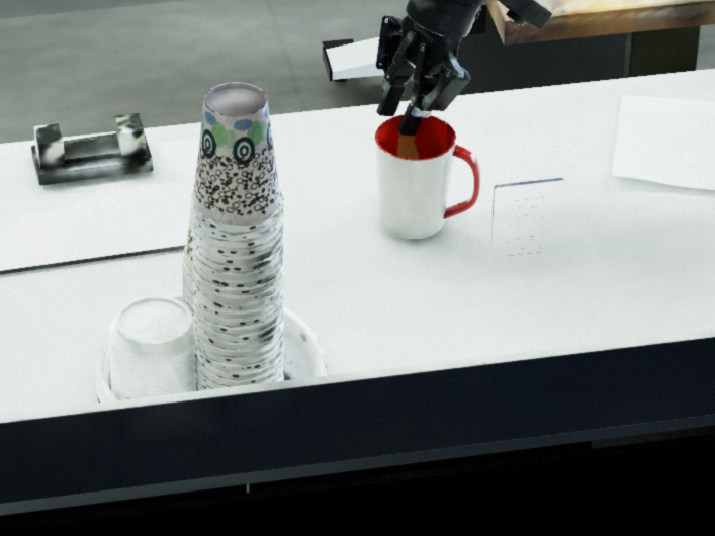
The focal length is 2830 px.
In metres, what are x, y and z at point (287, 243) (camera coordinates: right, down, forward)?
(-0.077, -0.027, 3.110)

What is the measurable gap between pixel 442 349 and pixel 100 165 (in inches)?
18.81

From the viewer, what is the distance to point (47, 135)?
3.17m

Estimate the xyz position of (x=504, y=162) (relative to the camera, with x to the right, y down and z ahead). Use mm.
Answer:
(168, -121, 3237)

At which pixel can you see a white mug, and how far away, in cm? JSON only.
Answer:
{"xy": [419, 173], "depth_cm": 305.4}

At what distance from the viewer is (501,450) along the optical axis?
2869mm

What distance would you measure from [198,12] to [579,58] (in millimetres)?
801

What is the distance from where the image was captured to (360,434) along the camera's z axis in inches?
110.83

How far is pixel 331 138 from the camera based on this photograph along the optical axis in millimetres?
3270

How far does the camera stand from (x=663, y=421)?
2.89 metres

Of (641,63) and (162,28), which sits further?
(162,28)

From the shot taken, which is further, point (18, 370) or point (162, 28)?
point (162, 28)

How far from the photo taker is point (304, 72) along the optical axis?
4.91 metres

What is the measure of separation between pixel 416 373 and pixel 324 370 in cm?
14.3

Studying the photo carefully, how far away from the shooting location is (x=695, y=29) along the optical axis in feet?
12.63

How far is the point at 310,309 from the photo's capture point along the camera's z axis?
3.02 m

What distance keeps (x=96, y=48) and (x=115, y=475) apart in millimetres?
2272

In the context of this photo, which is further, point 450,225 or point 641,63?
point 641,63
